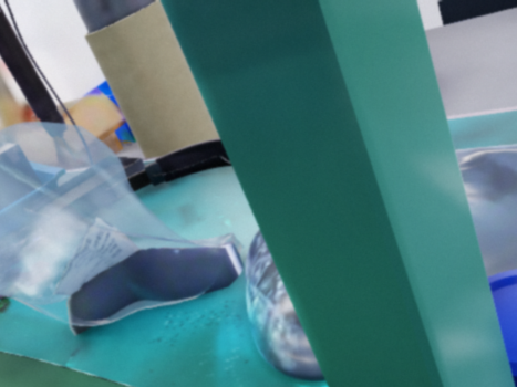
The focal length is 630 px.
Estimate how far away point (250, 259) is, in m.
0.476
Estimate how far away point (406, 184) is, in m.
0.167
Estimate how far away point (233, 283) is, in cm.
49.9
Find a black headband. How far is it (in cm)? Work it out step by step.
Location: (192, 155)
Endpoints: (174, 151), (181, 177)
Size in the image = sqrt((181 - 174)^2 + (177 - 151)^2) = 27 px
Actual size: about 3.4 cm
Distance = focal length * actual size / size in the image = 630 * 3.4 / 27 = 79.3 cm
